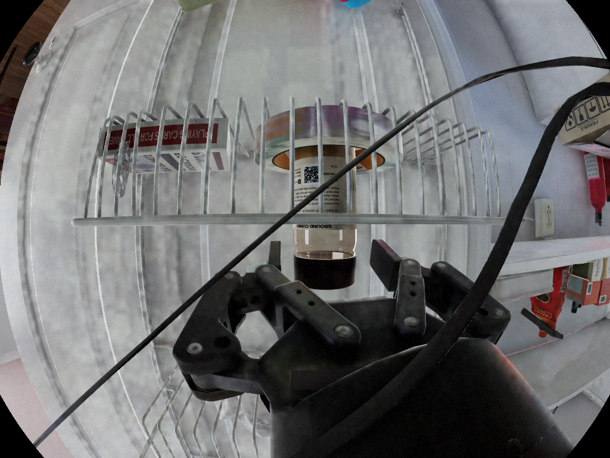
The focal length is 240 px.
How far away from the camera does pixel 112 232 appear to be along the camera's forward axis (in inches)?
7.99

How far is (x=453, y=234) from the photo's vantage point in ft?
0.789

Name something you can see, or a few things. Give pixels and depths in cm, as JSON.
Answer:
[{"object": "box", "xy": [570, 280], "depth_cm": 38.3}]

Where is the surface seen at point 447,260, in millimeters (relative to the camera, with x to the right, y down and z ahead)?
(164, 36, 240)

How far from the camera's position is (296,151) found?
0.152 metres

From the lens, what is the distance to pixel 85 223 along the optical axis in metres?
0.089

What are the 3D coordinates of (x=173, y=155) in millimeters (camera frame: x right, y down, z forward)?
(-80, -45, 126)

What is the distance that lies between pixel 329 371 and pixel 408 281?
58mm

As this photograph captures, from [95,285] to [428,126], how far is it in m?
0.447

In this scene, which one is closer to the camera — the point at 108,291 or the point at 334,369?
the point at 334,369

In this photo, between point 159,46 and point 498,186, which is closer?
point 498,186

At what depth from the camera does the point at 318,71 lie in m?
0.229

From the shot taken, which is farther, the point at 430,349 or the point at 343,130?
the point at 343,130

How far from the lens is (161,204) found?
209mm

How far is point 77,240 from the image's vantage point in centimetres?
20.2

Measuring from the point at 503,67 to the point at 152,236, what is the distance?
42.24 inches

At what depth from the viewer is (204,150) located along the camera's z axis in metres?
0.124

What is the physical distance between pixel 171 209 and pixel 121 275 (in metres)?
0.097
